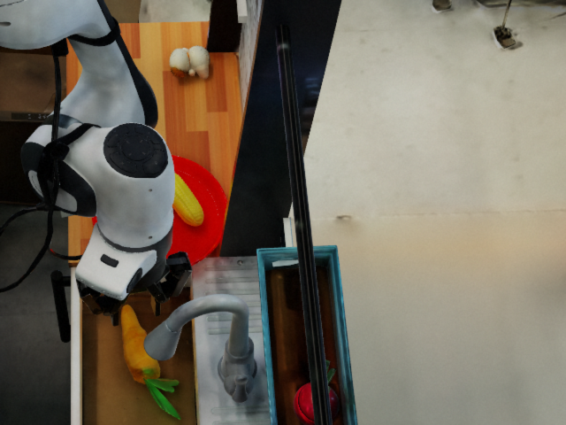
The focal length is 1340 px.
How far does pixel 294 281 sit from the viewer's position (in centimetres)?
161.7

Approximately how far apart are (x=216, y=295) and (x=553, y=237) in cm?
115.7

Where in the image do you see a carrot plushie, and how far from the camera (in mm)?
(147, 370), 1756 mm

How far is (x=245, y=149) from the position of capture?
155.9 cm

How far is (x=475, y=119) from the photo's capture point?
2.638m

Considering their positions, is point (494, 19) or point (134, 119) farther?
point (494, 19)

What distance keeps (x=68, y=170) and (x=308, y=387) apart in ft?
1.195

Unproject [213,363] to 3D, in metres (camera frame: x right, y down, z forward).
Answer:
(-0.088, 0.192, 1.704)

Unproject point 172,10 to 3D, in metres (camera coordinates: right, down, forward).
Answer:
(-0.223, -0.410, 2.718)

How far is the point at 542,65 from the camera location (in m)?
2.724

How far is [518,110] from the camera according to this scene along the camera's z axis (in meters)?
2.660

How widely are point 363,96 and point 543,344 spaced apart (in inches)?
24.10

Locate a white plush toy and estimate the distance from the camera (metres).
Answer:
(197,60), 1.906 metres

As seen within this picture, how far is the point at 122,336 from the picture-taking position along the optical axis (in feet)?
5.889

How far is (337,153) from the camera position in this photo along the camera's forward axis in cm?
256.9

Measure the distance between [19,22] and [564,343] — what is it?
4.575ft

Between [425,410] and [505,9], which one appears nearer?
[425,410]

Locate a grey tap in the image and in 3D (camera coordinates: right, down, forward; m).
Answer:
(156,347), at (-0.147, 0.156, 1.549)

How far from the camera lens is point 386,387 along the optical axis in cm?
232.3

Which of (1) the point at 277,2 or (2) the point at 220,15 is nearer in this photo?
(1) the point at 277,2
